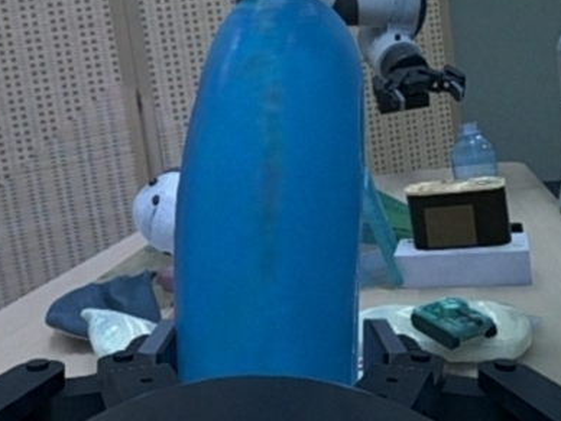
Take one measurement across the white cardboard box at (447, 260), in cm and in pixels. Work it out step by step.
Physical span ~ 12.7 cm
Edge pixels: (396, 262), (530, 259)
Span in the image = sqrt((530 - 396)**2 + (262 - 259)**2) = 134 px
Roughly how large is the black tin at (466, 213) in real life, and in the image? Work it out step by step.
Physical span ~ 9.6 cm
Edge pixels: (409, 218), (508, 210)
Span in the image = sqrt((508 - 409)**2 + (218 - 210)**2) = 99 px
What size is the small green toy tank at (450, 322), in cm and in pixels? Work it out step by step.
Physical span ~ 4.9 cm
Edge pixels: (420, 332), (481, 313)
Span in the image = sqrt((481 - 420)**2 + (332 - 313)**2) = 64 px
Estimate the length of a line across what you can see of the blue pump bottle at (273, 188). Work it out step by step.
Physical span ~ 5.1 cm
Edge pixels: (178, 185), (364, 191)
Span in the image = sqrt((364 - 178)**2 + (191 - 185)**2) = 186 px
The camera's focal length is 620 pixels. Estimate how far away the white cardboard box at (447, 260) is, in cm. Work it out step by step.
Distance from the camera = focal length * physical span / span in the image = 620 * 12.7 / 134 = 58.8 cm
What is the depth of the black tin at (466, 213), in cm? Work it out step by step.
Distance from the camera = focal length * physical span / span in the image = 620 * 9.6 / 99 = 60.1 cm
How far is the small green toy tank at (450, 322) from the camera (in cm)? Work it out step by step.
Distance from the camera = focal length * physical span / span in the image = 620 * 4.9 / 64 = 47.5 cm
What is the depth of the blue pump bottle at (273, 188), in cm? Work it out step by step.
Distance from the camera = focal length * physical span / span in the image = 620 * 5.1 / 186 = 17.0 cm
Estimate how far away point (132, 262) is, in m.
0.795
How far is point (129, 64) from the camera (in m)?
1.496
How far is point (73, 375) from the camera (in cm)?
54.5
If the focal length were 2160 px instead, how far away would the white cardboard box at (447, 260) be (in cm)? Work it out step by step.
Distance from the camera = focal length * physical span / span in the image = 2160 * 12.7 / 134 = 204.7 cm
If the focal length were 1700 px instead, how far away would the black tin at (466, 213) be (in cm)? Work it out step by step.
Distance from the camera = focal length * physical span / span in the image = 1700 * 9.6 / 99 = 164.8 cm
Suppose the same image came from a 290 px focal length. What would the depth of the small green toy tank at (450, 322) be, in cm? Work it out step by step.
Distance from the camera = focal length * physical span / span in the image = 290 * 4.9 / 64 = 22.2 cm
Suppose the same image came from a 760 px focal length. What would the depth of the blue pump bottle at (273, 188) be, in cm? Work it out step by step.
Distance from the camera = focal length * physical span / span in the image = 760 * 5.1 / 186 = 20.8 cm
